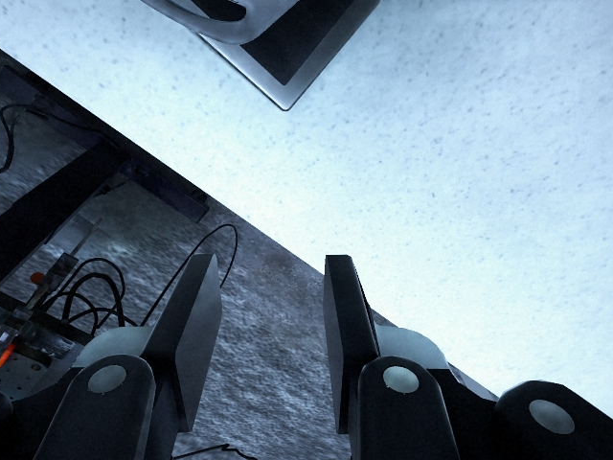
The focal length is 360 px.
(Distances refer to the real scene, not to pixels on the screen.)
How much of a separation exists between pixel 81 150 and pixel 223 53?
108.4 centimetres

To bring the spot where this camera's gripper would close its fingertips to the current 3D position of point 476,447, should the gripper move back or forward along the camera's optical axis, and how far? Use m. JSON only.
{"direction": "back", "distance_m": 0.049}

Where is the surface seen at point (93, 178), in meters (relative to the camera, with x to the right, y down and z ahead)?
(-0.495, -0.119, 0.805)

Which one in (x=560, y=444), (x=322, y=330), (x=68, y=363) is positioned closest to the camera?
(x=560, y=444)

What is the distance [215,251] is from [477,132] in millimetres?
1142

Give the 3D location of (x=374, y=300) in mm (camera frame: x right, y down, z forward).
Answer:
(51, 54, 273)

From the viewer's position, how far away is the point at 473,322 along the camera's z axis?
0.969ft

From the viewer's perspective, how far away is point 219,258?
1.280m

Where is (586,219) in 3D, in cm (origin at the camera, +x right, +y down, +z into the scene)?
(19.3, -0.7, 25.4)

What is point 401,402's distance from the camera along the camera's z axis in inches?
1.96

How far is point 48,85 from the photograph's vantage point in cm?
93.5

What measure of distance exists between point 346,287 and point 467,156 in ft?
0.582

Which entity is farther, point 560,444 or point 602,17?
point 602,17

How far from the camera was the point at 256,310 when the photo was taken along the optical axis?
142.3 cm

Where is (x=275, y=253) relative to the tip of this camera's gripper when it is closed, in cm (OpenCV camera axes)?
(-10.6, 7.1, 119.5)

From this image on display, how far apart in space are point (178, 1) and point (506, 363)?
1.201 ft

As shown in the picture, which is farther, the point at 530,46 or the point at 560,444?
the point at 530,46

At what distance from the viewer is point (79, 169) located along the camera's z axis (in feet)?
2.595

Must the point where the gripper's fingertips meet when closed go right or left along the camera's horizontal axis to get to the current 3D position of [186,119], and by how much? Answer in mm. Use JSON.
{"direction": "left", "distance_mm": 57}

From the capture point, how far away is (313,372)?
1.643 m

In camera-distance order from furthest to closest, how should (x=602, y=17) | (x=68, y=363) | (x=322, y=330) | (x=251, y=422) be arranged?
(x=251, y=422), (x=322, y=330), (x=68, y=363), (x=602, y=17)

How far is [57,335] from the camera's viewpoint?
42.8 centimetres

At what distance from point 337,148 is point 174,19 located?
126 millimetres

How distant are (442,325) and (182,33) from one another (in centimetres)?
27.2

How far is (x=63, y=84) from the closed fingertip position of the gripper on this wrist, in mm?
166

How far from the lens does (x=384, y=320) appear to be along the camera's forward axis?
151.7 cm

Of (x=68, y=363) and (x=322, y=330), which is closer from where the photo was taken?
(x=68, y=363)
